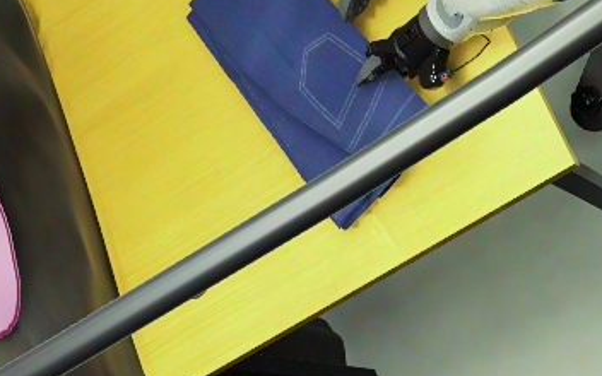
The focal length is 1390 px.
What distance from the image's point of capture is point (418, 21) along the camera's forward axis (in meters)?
2.011

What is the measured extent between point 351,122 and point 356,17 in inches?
7.68

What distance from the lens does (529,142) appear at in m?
2.040

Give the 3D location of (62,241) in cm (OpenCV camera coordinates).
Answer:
(-37.1, 8.3, 219.9)

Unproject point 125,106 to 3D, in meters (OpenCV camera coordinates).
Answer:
(-0.303, -0.141, 2.428)

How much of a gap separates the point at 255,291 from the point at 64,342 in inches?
58.17

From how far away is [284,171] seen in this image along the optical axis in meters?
2.243

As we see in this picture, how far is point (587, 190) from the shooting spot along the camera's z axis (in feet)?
7.428

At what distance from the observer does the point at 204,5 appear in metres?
2.342

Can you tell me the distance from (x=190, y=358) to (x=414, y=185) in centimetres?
47.1

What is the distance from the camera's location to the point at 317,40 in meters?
2.184

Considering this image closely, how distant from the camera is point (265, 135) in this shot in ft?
7.459

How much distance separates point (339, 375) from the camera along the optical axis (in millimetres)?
2766

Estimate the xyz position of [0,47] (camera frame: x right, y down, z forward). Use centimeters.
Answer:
(-50.4, -23.8, 236.8)

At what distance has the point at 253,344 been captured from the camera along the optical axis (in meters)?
2.216
